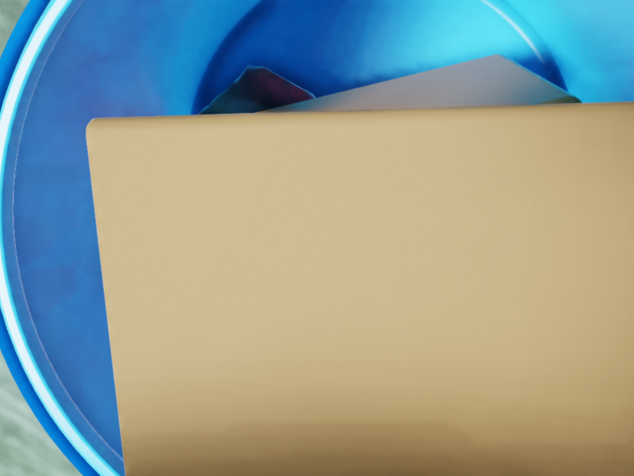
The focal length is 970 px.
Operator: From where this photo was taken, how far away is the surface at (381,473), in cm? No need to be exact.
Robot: The surface at (381,473) appears at a camera distance of 8 cm.
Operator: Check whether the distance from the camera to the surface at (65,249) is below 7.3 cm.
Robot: No
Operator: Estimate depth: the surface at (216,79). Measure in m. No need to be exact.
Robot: The surface at (216,79) is at a depth of 0.23 m.
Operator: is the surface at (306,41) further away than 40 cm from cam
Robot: No
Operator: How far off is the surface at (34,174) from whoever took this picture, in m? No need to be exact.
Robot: In camera coordinates, the surface at (34,174) has a depth of 0.14 m.
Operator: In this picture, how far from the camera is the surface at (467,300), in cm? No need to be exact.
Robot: The surface at (467,300) appears at a camera distance of 8 cm.
